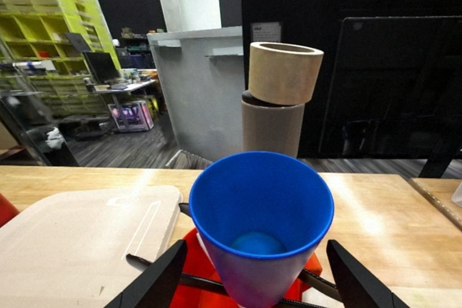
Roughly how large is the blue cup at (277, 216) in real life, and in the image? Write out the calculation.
Real span ≈ 7.5 cm
Edge pixels: (207, 251), (330, 191)
Span in pixels = sqrt((330 - 207)^2 + (251 - 191)^2) = 137 px
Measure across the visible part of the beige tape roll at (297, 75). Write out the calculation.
Real span ≈ 5.9 cm
Edge pixels: (249, 70), (316, 78)
Span in pixels = sqrt((316 - 249)^2 + (78 - 70)^2) = 67 px
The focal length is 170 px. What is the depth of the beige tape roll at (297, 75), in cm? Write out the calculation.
Depth = focal length * real span / span in pixels = 170 * 5.9 / 67 = 15.0 cm
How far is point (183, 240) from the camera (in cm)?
10.1
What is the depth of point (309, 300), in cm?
21.6
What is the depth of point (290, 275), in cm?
8.8
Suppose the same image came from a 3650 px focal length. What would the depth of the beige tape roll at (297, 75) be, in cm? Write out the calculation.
Depth = focal length * real span / span in pixels = 3650 * 5.9 / 67 = 321.4 cm
